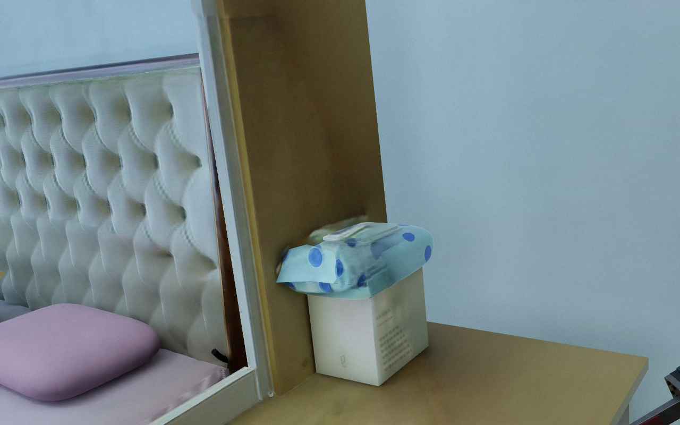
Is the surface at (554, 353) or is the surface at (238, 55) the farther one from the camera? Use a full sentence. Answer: Of the surface at (554, 353) and the surface at (238, 55), the one farther from the camera is the surface at (554, 353).
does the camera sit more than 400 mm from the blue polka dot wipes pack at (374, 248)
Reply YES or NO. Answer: YES.
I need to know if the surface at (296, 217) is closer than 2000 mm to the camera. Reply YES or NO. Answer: YES.
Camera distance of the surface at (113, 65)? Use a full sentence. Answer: In this image, the depth of the surface at (113, 65) is roughly 1713 mm.
